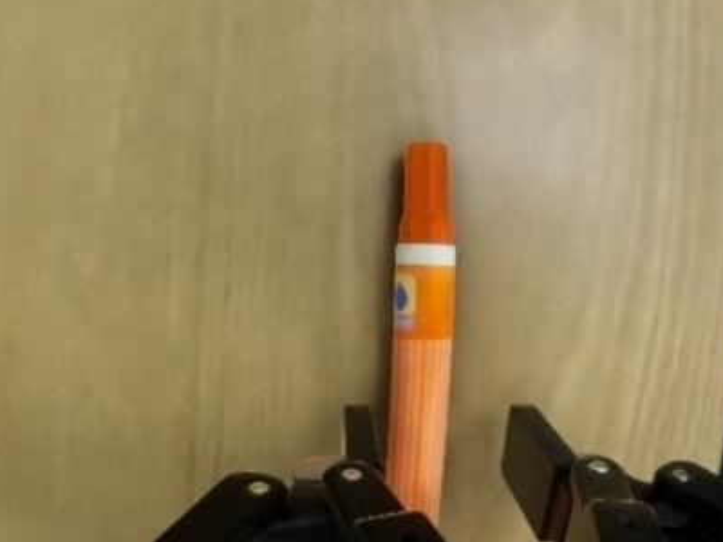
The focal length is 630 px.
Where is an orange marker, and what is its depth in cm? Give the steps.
Location: (413, 322)
Edges: (392, 383), (447, 386)
Span in the image = √((447 − 392)² + (386 − 383)²) = 55 px
Real span ≈ 1.5 cm
Depth = focal length × real span / span in the image = 630 × 1.5 / 55 = 17.2 cm
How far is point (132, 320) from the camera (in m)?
0.179
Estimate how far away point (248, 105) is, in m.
0.176
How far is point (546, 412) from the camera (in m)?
0.176
